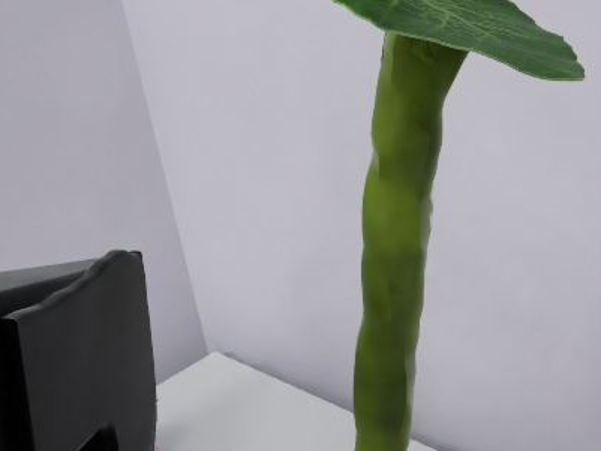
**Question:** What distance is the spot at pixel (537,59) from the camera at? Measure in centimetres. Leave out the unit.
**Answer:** 8.1

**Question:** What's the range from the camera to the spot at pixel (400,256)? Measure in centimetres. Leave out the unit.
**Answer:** 10.6

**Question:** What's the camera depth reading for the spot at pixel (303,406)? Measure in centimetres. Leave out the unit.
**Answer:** 85.8

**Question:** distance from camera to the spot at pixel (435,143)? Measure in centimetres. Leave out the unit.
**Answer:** 10.3

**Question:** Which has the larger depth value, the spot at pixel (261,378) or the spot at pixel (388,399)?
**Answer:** spot at pixel (261,378)

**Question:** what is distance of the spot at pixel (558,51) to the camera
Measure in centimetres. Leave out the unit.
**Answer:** 8.5

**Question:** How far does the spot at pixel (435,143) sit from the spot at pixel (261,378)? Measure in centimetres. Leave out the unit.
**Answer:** 80.9

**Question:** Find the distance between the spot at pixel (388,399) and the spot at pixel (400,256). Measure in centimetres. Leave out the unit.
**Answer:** 1.5

